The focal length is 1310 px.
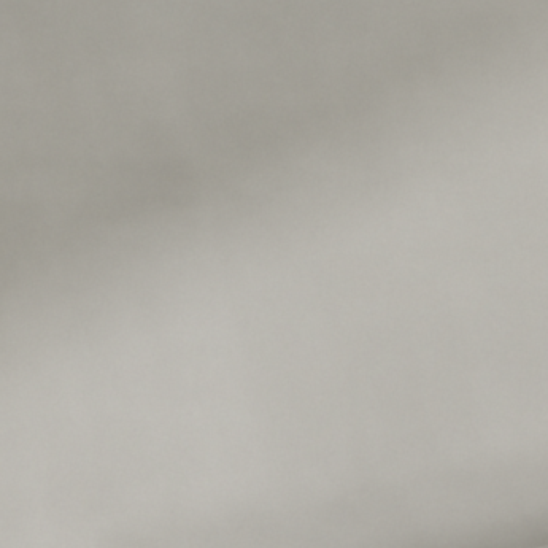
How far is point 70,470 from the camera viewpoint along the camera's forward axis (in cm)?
97.5

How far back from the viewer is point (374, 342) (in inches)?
39.59

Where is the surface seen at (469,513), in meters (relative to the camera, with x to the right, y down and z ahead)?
(0.146, 0.180, 0.979)

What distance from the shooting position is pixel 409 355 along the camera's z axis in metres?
1.004

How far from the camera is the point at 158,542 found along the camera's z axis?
0.966m

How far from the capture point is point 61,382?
0.990m

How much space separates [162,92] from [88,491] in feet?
1.051

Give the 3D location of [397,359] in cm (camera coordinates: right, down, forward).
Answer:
(9.5, 6.6, 100.3)

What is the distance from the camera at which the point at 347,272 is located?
1017 millimetres

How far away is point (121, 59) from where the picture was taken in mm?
1050

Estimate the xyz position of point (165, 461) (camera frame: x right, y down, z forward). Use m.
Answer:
(-0.082, 0.141, 0.979)

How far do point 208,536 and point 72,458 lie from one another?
0.388ft

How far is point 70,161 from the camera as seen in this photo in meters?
1.030

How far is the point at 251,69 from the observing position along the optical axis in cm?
105.2
